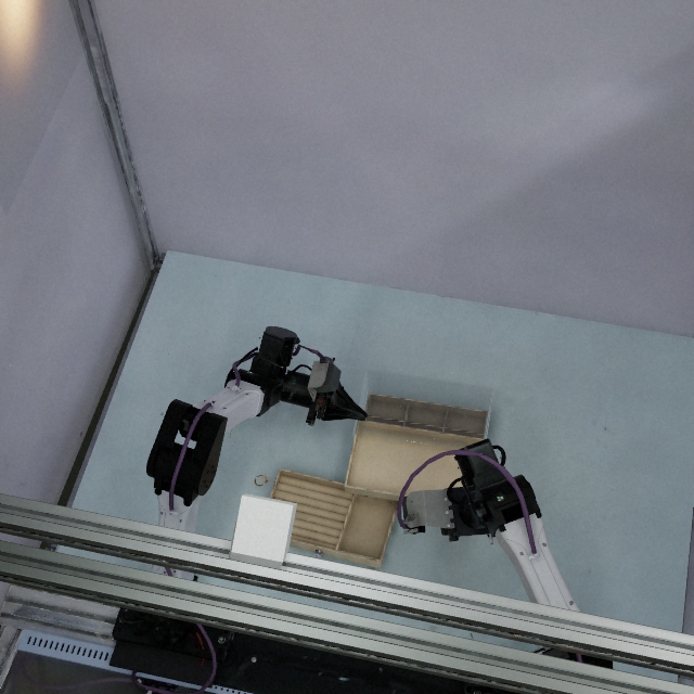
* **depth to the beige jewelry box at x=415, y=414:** 2.29 m.
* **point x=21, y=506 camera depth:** 1.25 m.
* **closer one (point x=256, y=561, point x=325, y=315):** Point x=256, y=561.
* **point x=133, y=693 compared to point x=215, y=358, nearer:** Point x=133, y=693.
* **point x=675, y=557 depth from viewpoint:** 2.23 m.
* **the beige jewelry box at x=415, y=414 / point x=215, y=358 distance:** 0.44 m.
